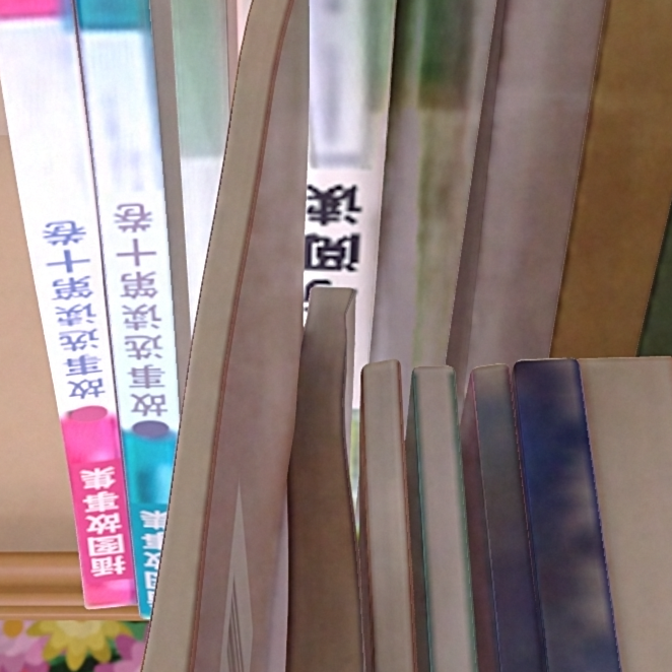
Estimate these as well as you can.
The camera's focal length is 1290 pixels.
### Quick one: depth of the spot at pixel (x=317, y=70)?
Approximately 28.2 cm

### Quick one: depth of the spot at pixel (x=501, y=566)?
Approximately 19.0 cm

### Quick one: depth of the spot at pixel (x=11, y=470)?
Approximately 101.4 cm

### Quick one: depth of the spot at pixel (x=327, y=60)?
Approximately 28.1 cm

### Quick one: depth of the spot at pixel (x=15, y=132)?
Approximately 29.2 cm

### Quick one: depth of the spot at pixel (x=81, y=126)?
Approximately 29.4 cm

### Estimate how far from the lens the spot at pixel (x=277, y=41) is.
Approximately 18.7 cm

